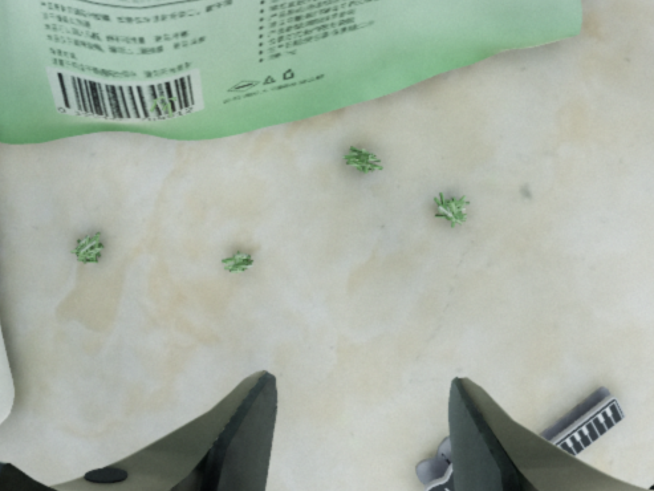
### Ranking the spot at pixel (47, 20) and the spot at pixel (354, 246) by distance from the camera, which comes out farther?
spot at pixel (354, 246)

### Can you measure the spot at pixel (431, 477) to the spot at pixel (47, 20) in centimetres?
25.0

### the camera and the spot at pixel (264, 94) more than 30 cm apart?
No

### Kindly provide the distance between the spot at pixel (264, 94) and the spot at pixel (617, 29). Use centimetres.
16.4

